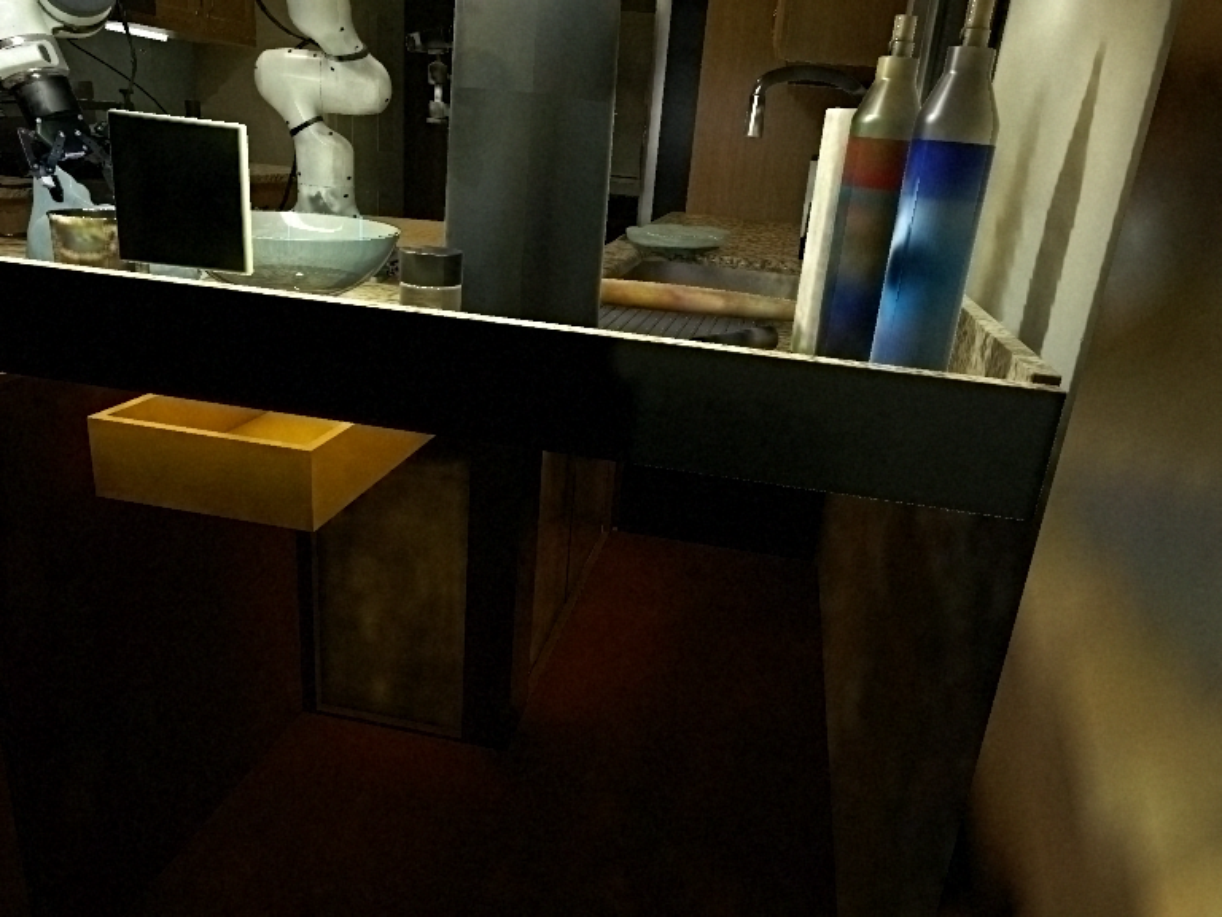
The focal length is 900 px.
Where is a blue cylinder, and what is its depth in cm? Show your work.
Position in the image: (941, 195)
Endpoints: (904, 175), (986, 192)
Apparent size = √((986 − 904)² + (192 − 175)²) = 84 px
Real size ≈ 6.6 cm
Distance = focal length × real size ÷ apparent size = 900 × 6.6 ÷ 84 = 70.7 cm
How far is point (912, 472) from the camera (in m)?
0.699
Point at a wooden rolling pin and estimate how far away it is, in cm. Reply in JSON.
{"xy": [769, 308], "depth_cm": 129.7}
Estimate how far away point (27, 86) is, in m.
1.240
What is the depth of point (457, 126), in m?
0.823
